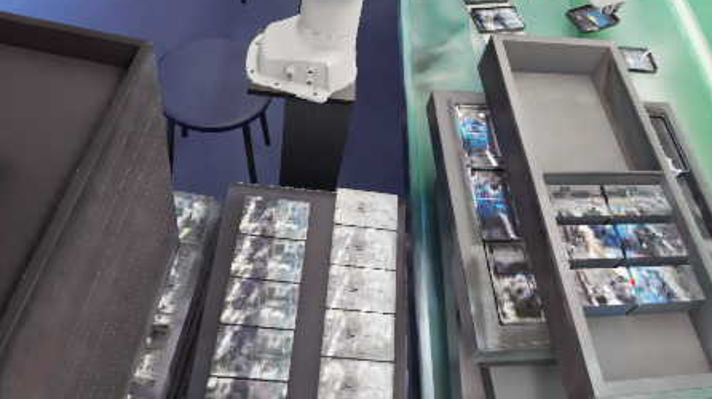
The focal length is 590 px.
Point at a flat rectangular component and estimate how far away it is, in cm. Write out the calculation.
Position in the image: (497, 192)
Opposite edges: (475, 206), (512, 199)
Size in the image = sqrt((512 - 475)^2 + (206 - 199)^2) = 38 px
Actual size ≈ 5.8 cm
Distance from the camera = focal length * actual size / size in the image = 590 * 5.8 / 38 = 90.1 cm
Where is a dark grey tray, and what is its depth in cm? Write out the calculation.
Position in the image: (304, 337)
Opposite edges: (206, 290), (407, 290)
Size in the image = 407 - 206 = 201 px
Actual size ≈ 30.5 cm
Distance from the camera = focal length * actual size / size in the image = 590 * 30.5 / 201 = 89.5 cm
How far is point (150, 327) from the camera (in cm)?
90.0
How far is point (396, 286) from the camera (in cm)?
93.4
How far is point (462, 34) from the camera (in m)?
1.383
